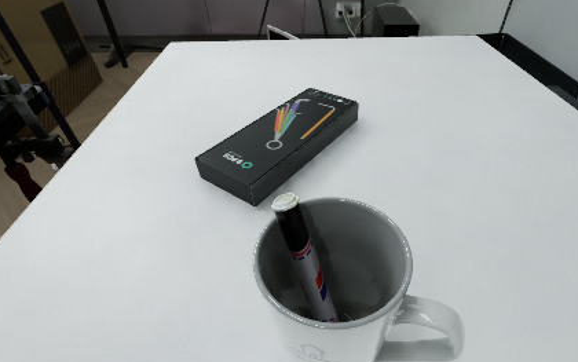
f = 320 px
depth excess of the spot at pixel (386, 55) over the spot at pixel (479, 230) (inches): 15.9
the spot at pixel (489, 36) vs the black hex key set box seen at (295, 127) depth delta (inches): 26.2
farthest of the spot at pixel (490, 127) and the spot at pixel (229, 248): spot at pixel (490, 127)
